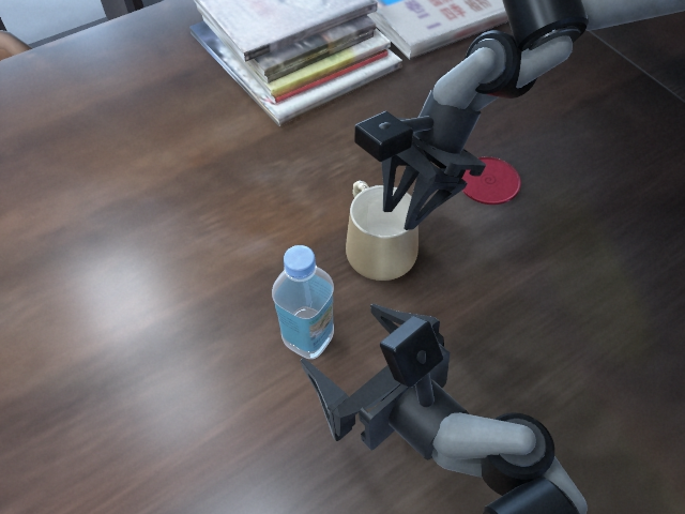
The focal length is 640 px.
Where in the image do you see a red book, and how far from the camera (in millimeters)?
[320,79], 995 millimeters

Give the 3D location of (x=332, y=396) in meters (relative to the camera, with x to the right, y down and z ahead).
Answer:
(-0.009, 0.123, 0.558)

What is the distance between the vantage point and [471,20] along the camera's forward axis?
3.524ft

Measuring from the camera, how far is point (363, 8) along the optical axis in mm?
1015

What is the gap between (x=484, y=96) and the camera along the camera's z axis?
25.20 inches

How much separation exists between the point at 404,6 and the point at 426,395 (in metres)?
0.78

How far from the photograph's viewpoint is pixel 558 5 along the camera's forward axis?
0.55m

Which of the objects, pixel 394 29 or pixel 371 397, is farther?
pixel 394 29

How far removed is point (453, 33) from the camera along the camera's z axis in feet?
3.49

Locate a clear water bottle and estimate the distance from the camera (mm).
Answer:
[303, 308], 641 mm

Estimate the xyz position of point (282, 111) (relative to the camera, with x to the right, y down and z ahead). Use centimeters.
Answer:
(-9.2, -22.1, 96.7)

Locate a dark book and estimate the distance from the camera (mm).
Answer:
[292, 67], 979 mm

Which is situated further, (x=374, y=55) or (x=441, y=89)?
(x=374, y=55)

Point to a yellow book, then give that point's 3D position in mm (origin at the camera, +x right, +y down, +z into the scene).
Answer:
[356, 53], at (23, -325, 1013)

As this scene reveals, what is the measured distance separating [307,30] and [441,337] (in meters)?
0.59

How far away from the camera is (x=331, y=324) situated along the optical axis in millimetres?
720

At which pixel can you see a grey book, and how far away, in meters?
(326, 40), 0.993 meters

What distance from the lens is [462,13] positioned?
1086 millimetres

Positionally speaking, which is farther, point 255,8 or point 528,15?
point 255,8

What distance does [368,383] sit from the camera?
56.2cm

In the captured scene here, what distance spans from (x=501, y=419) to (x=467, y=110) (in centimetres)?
30.1

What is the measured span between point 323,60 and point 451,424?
0.66 meters
